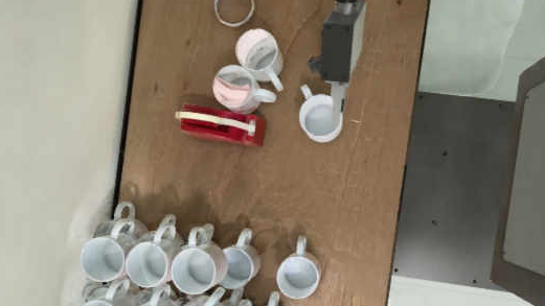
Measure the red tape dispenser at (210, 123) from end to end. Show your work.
Actual span ≈ 18.6 cm
Endpoints: (174, 117), (264, 133)
Span in pixels = √((264 − 174)² + (133 − 117)²) = 91 px
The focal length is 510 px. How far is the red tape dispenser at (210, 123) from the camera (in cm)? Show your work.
Depth = focal length × actual span / span in pixels = 510 × 18.6 / 91 = 104.2 cm
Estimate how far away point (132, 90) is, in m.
1.12
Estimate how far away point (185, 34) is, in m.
1.11
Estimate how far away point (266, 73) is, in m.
1.02
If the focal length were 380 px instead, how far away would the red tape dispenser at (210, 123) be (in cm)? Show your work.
Depth = focal length × actual span / span in pixels = 380 × 18.6 / 91 = 77.7 cm
